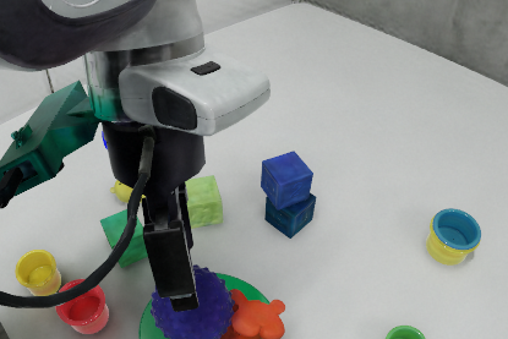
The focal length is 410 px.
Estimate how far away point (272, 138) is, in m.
0.780
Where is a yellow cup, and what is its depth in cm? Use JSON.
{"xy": [432, 245], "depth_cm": 57.0}
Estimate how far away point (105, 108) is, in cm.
23.7
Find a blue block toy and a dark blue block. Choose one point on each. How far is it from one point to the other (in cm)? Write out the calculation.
Blue block toy: at (287, 174), depth ~ 55.3 cm
Dark blue block: at (300, 212), depth ~ 57.1 cm
Gap across the image ~ 6.1 cm
Depth gap = 57.1 - 55.3 = 1.8 cm
Straight-line distance = sqrt(gap across the image**2 + depth gap**2) = sqrt(6.1**2 + 1.8**2) = 6.4 cm
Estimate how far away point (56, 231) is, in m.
0.542
